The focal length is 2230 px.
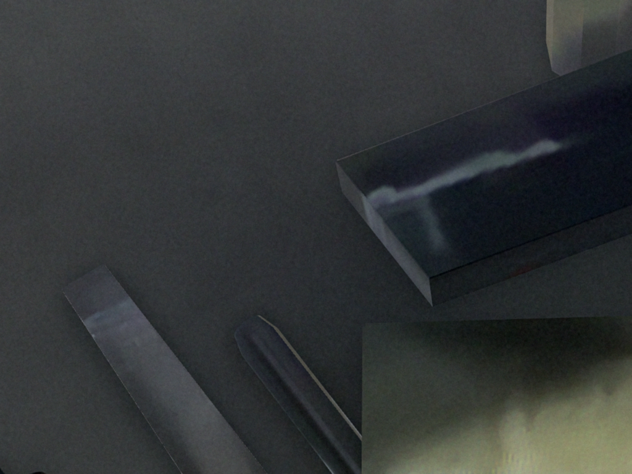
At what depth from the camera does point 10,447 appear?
0.548 metres

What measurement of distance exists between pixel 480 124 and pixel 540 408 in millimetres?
74

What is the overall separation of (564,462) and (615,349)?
2.9 centimetres

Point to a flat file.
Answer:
(186, 420)

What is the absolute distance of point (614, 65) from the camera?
54.0 centimetres

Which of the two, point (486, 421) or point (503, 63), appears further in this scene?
point (503, 63)

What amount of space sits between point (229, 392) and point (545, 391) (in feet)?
0.273

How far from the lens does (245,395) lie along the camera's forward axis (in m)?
0.547

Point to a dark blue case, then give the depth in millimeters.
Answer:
[519, 198], 531 millimeters

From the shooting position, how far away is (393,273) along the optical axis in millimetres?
554

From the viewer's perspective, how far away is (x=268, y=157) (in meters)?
0.568

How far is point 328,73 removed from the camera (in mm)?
574

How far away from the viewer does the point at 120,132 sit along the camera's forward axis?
57.4cm

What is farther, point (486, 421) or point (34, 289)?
point (34, 289)

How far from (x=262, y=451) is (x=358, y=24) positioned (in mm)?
115

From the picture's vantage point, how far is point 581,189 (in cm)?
53.0

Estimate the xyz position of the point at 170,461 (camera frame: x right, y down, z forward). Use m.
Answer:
(-0.035, 0.055, 0.543)

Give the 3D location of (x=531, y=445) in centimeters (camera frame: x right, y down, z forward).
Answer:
(4.9, 4.7, 50.5)

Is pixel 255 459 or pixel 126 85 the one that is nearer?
pixel 255 459
